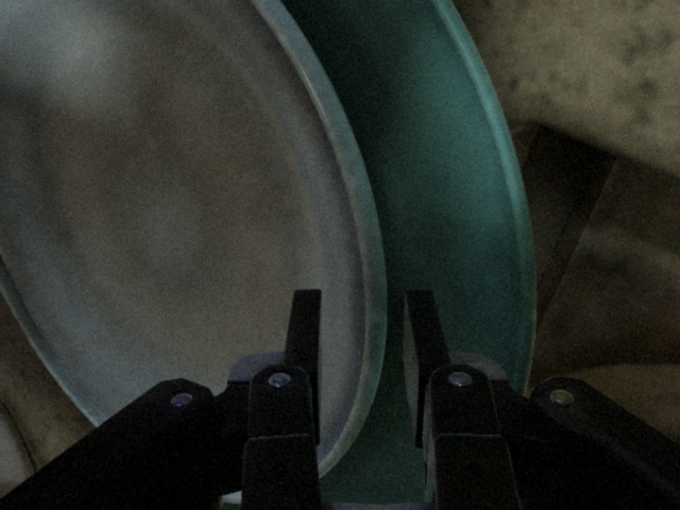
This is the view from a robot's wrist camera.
What's the extra depth of the spot at (204, 33) beyond the spot at (576, 435)?
Answer: Relative to the spot at (576, 435), the spot at (204, 33) is further back by 8.5 cm.
What depth does the camera see the spot at (33, 324) at?
Answer: The z-distance from the camera to the spot at (33, 324) is 32.7 cm.
In this picture, how far from the camera is the spot at (414, 30)?
Answer: Seen from the camera, the spot at (414, 30) lies at a depth of 16.9 cm.
Range to the spot at (136, 338)?
Answer: The camera sees the spot at (136, 338) at a depth of 30.3 cm.
Give me the range from the camera to the spot at (411, 174).
Answer: The estimated depth of the spot at (411, 174) from the camera is 19.2 cm.
what is distance between the spot at (576, 435) and the spot at (136, 338)
Answer: As the crow flies, the spot at (576, 435) to the spot at (136, 338) is 22.3 cm.
